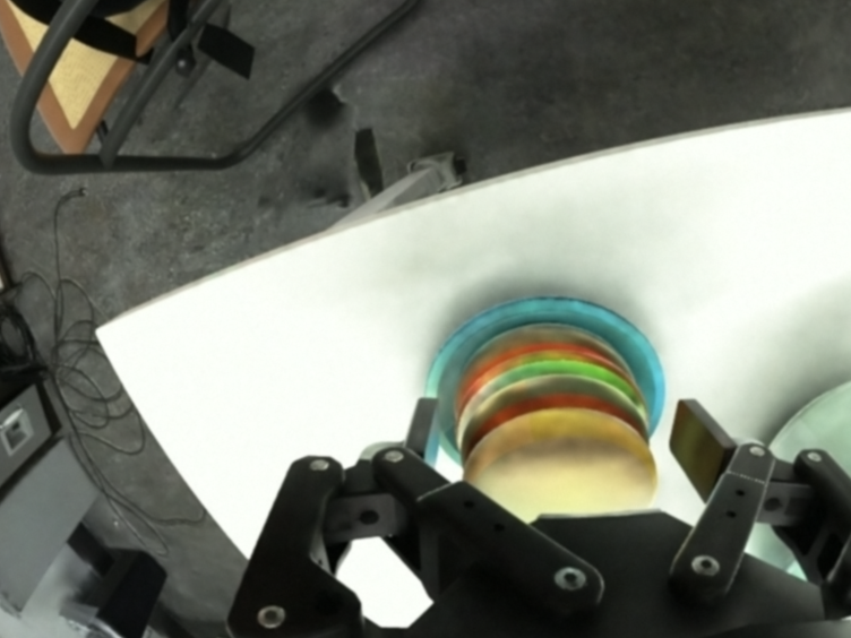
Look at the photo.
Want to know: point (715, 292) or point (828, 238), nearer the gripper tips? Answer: Point (715, 292)
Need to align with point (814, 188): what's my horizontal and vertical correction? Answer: Right: 11.2 cm, up: 8.9 cm
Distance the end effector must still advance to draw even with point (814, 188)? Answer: About 1.0 cm
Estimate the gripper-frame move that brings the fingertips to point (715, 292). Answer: Right: 6.9 cm, up: 4.2 cm, forward: 1.7 cm
